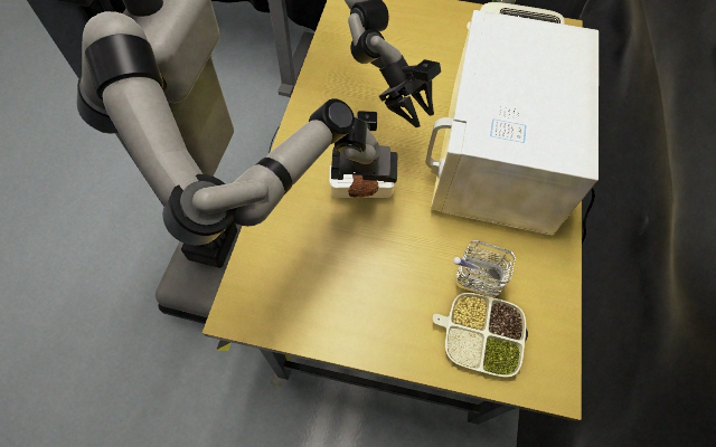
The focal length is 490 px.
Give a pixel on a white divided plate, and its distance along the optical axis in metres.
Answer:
(490,301), 1.056 metres

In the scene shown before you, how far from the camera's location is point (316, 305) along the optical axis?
1.063 metres

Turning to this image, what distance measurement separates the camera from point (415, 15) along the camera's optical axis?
1.507 meters

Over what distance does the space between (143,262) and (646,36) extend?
1786 millimetres

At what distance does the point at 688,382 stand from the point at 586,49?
0.715 m

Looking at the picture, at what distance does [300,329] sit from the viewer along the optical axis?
40.87 inches

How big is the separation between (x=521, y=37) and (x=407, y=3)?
54.9cm

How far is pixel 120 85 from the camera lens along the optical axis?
639 mm

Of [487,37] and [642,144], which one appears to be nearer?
[487,37]

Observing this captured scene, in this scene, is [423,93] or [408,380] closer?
[408,380]

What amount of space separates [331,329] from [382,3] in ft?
2.223

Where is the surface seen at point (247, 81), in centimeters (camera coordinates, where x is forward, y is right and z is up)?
(229.8, -52.1, 67.5)

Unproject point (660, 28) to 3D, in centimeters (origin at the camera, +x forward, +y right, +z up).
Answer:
(115.8, 72.2, 46.6)

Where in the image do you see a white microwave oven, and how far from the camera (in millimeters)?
[495,125], 983 millimeters

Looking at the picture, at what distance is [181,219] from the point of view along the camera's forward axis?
635 mm

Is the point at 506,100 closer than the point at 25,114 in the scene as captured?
Yes

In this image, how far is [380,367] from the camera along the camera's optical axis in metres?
1.004

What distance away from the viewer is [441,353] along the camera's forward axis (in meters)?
1.020

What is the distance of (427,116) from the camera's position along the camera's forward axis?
4.326ft
